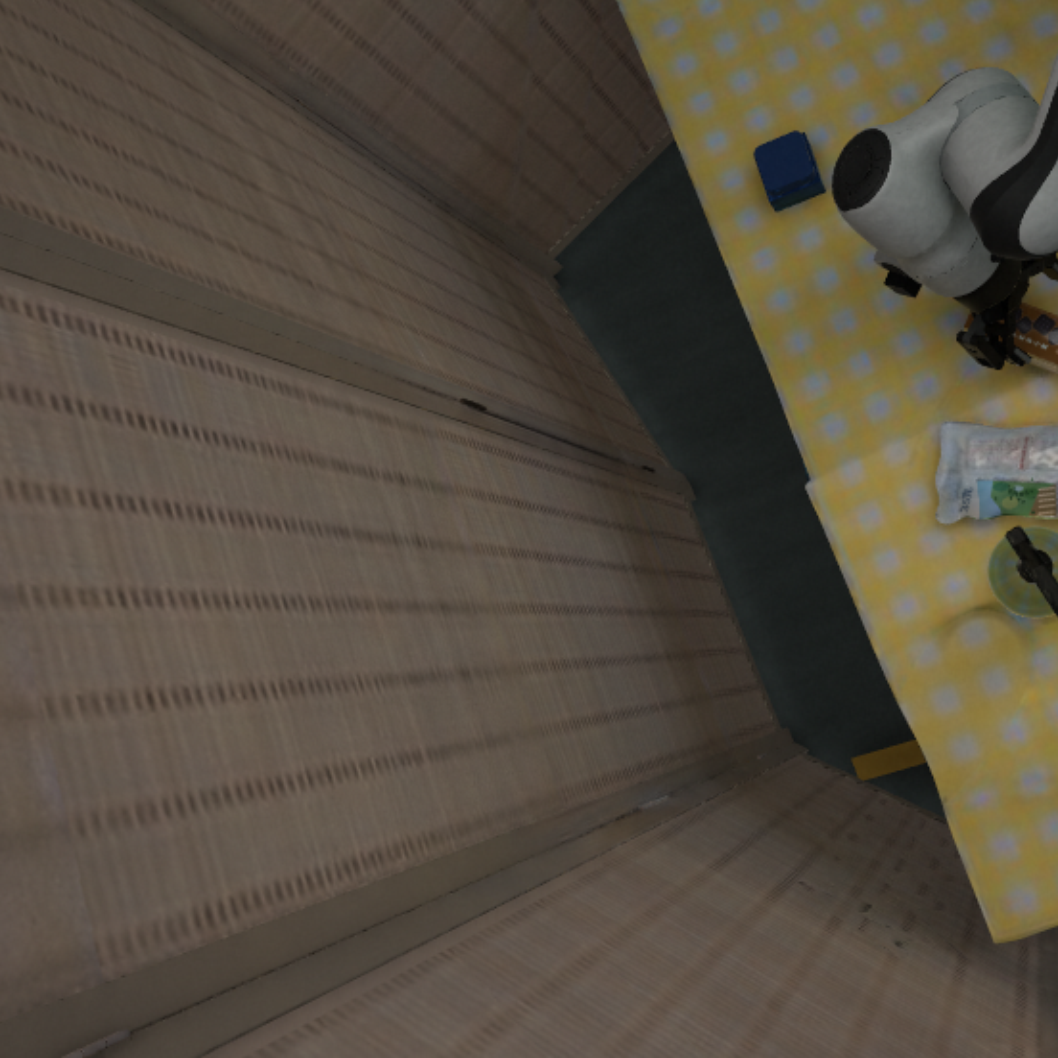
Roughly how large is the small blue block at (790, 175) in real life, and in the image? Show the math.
Physical span ≈ 7.8 cm
Opposite edges: (778, 138), (799, 202)
Span in pixels = √((799 − 778)² + (202 − 138)²) = 67 px
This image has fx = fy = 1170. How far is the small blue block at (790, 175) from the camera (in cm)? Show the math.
Distance from the camera = focal length × physical span ÷ span in pixels = 1170 × 7.8 ÷ 67 = 136.2 cm
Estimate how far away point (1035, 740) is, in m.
1.255
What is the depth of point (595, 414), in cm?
187.9
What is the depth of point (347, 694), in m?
0.895
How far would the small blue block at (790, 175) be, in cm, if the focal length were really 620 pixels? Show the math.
Distance from the camera = focal length × physical span ÷ span in pixels = 620 × 7.8 ÷ 67 = 72.2 cm
